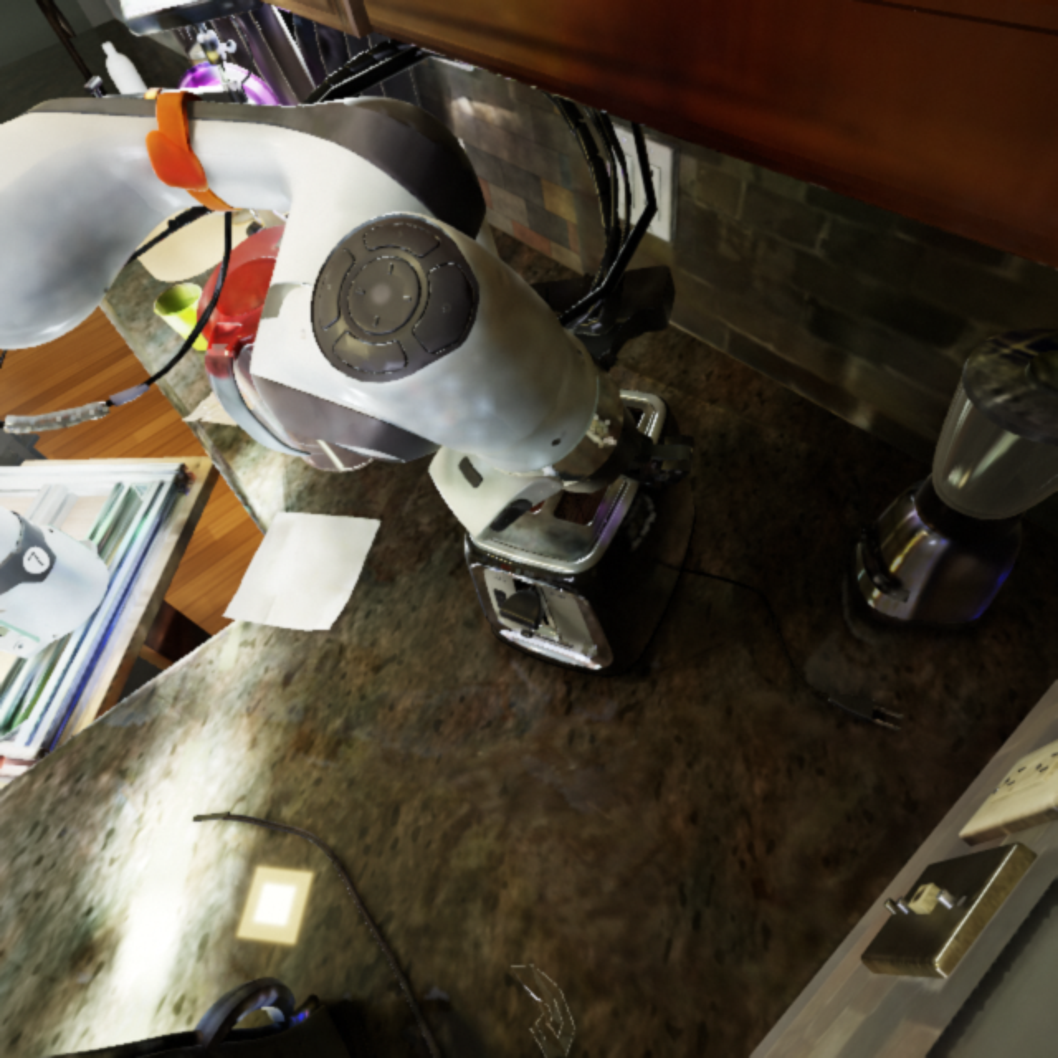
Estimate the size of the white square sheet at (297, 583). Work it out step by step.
Physical span ≈ 15.9 cm
Opposite edges: (275, 626), (333, 516)
Span in the image = √((333 - 275)² + (626 - 516)²) = 124 px
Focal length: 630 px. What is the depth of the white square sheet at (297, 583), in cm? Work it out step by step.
Distance = focal length × physical span / span in the image = 630 × 15.9 / 124 = 80.8 cm
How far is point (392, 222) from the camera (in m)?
0.252
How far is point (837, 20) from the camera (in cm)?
17.4
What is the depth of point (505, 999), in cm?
51.5
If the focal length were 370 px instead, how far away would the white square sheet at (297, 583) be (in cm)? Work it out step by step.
Distance = focal length × physical span / span in the image = 370 × 15.9 / 124 = 47.4 cm
